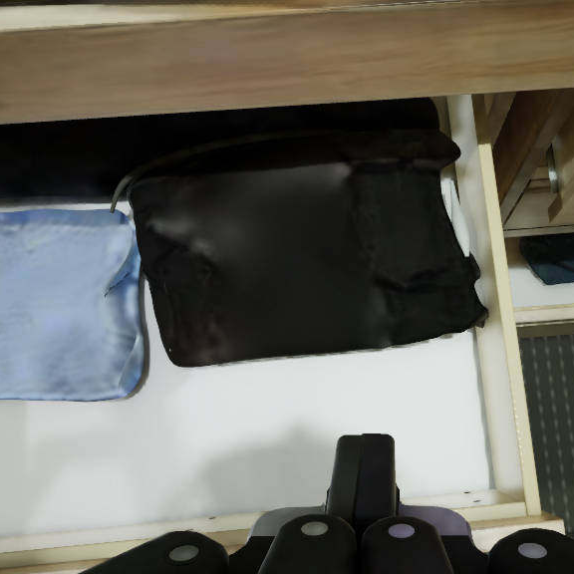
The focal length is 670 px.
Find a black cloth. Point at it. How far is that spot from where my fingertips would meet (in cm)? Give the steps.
Where the fingertips would meet: pixel (365, 477), depth ≈ 14.5 cm
Black cloth: pixel (378, 209), depth ≈ 66.4 cm
Ahead = object depth - fingertip depth = 66.4 - 14.5 = 51.9 cm
Right of the fingertips ≈ 0.1 cm
Down from the fingertips ≈ -11.8 cm
Distance = √(ahead² + right² + down²) = √(51.9² + 0.1² + (-11.8)²) = 53.2 cm
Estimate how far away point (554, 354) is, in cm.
128.8
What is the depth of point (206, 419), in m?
0.707
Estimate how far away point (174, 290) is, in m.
0.656
